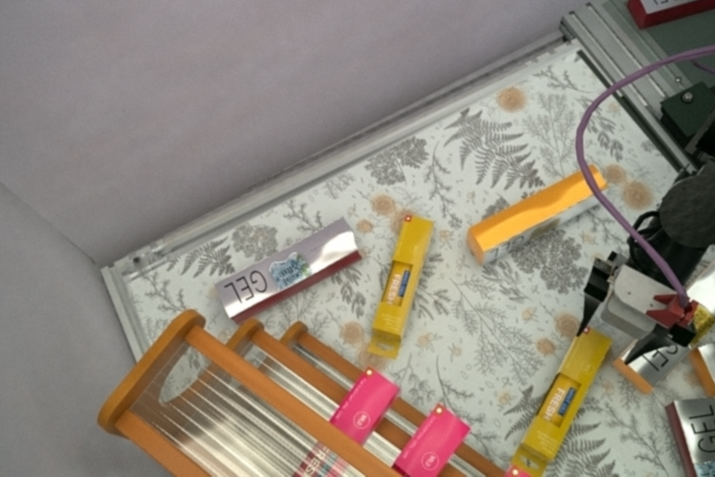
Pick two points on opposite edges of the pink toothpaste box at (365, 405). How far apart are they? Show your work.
Real size ≈ 3.9 cm
Opposite edges: (348, 393), (382, 418)
Size in pixels = sqrt((382 - 348)^2 + (418 - 393)^2) = 42 px
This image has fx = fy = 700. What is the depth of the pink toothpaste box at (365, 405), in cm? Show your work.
Depth = focal length * real size / size in pixels = 700 * 3.9 / 42 = 65.0 cm
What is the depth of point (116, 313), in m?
0.921
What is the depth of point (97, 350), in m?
0.765
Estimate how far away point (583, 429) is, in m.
0.811
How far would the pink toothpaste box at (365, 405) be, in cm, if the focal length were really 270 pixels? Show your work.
Depth = focal length * real size / size in pixels = 270 * 3.9 / 42 = 25.1 cm
